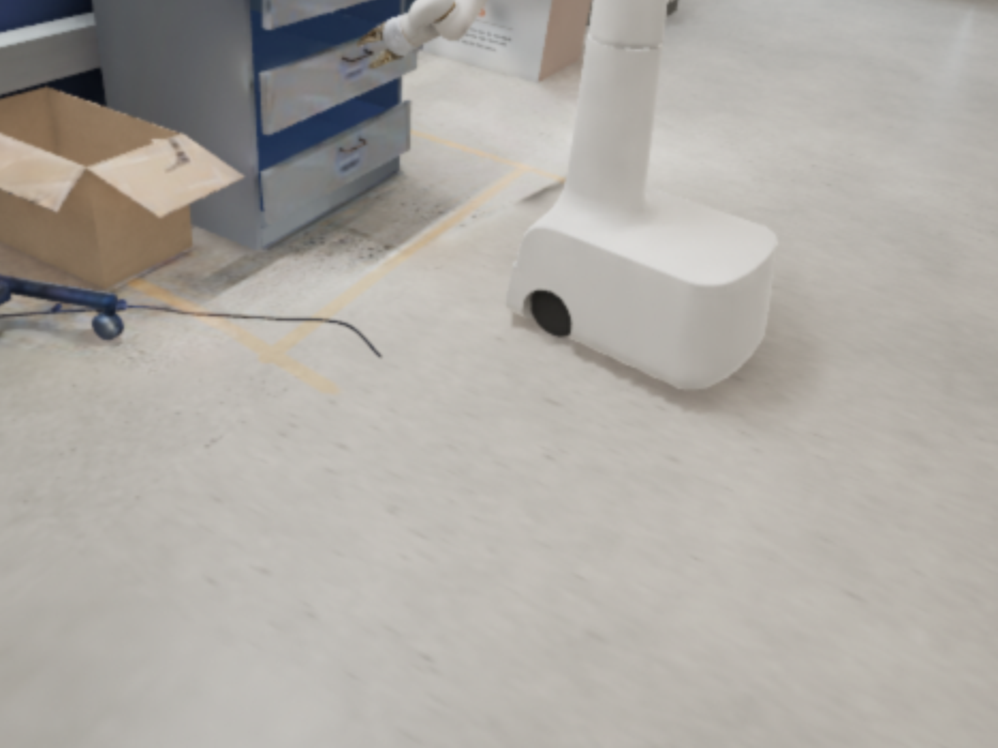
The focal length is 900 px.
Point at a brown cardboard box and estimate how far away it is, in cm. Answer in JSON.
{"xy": [105, 187], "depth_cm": 194.8}
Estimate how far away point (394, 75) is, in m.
2.448
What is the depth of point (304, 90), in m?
2.124
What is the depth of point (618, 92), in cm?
180.9
